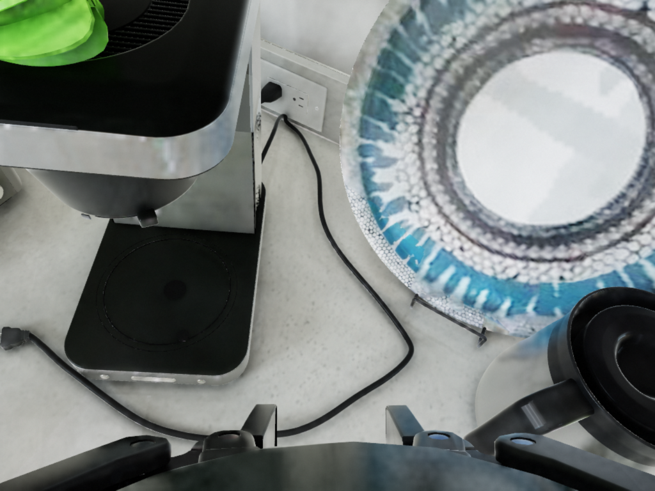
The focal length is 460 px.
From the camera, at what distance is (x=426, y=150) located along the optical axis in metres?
0.50

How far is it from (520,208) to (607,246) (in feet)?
0.30

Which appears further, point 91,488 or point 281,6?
point 281,6

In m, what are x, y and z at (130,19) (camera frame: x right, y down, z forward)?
(-0.097, -0.112, 0.225)

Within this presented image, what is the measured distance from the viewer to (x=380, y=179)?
0.53m

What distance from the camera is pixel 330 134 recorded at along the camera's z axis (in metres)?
0.69

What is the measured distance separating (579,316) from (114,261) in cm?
45.9

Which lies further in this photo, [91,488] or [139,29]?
[139,29]

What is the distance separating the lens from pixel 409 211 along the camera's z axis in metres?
0.53

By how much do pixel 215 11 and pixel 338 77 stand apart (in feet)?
1.32

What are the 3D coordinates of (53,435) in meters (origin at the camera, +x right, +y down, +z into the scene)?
(-0.254, 0.176, 0.423)

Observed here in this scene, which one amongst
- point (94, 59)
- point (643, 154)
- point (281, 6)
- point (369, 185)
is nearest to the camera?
point (94, 59)

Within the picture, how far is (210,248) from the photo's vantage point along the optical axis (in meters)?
0.52

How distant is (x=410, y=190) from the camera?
1.718ft

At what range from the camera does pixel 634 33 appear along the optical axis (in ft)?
1.33

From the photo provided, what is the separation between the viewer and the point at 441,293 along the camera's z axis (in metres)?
0.54

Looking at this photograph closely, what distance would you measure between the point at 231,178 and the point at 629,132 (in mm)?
384

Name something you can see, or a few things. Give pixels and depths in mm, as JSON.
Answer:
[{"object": "plate stand", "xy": [483, 339], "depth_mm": 501}]
